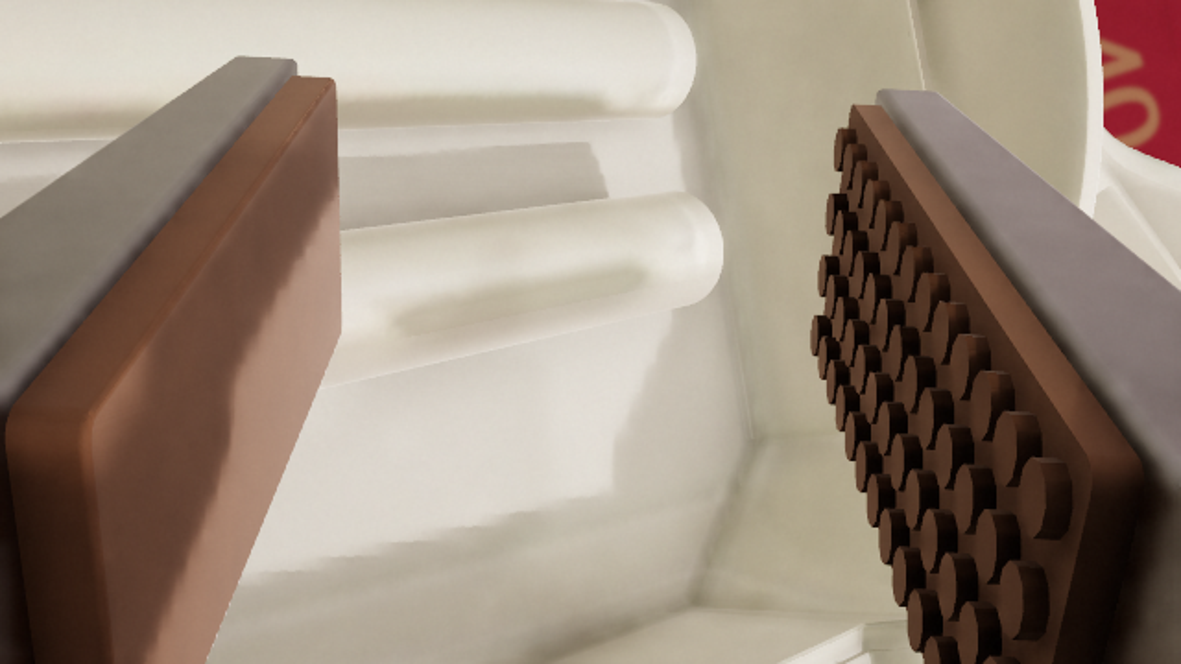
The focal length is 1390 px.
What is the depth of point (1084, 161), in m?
0.301
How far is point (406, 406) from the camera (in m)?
0.270
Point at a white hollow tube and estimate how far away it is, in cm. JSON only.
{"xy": [473, 299], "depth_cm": 24.8}
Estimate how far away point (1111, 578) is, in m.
0.053
